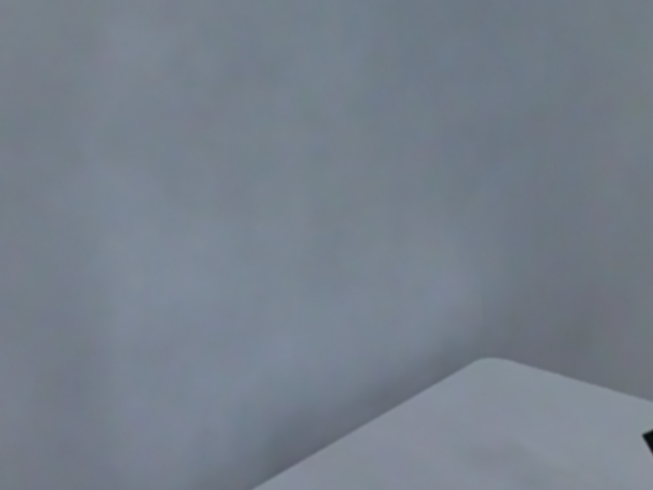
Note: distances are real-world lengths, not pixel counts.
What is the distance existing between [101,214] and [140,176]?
0.036 metres

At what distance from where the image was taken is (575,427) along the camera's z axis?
2.146ft

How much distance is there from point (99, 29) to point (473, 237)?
50.0cm

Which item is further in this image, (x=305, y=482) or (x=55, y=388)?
(x=305, y=482)

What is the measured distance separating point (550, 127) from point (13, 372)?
2.339 ft

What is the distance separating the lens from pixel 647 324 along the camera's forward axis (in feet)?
4.394

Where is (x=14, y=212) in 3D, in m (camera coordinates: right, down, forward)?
(-0.172, -0.018, 0.376)

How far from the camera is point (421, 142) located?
26.69 inches

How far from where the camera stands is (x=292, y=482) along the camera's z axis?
1.812ft

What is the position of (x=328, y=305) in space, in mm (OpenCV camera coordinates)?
(1, 51, 607)

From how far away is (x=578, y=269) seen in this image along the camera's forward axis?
1.039 metres

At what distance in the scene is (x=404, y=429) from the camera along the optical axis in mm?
640

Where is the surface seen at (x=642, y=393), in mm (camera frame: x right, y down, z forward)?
(580, 271, 1379)

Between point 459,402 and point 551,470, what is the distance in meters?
0.124

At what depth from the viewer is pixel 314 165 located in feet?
1.851

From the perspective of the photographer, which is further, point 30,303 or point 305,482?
point 305,482

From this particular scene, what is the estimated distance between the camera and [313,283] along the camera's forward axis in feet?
1.924

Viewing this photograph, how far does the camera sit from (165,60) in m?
0.436

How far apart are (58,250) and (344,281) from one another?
0.279 m

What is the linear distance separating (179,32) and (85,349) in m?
0.209
